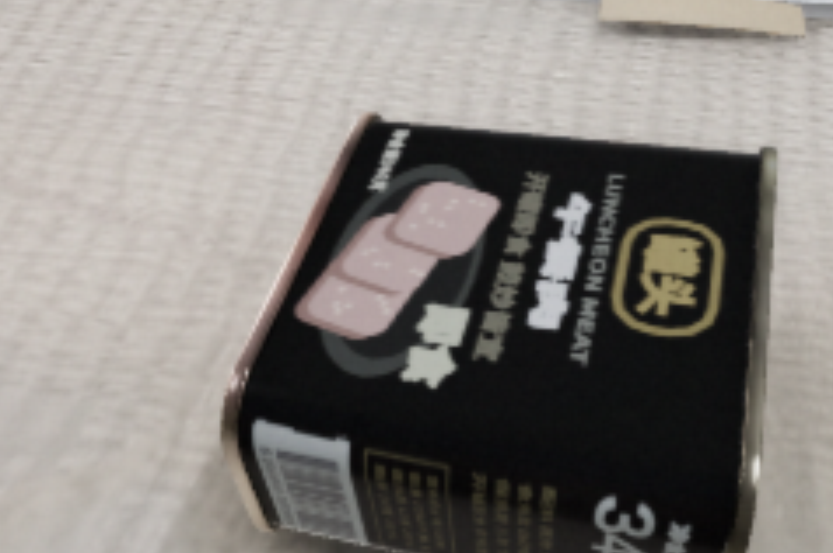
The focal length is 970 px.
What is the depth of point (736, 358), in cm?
16.4
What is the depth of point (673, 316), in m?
0.171
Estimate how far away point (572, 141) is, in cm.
20.3
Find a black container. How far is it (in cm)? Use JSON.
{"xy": [414, 337], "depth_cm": 17.0}
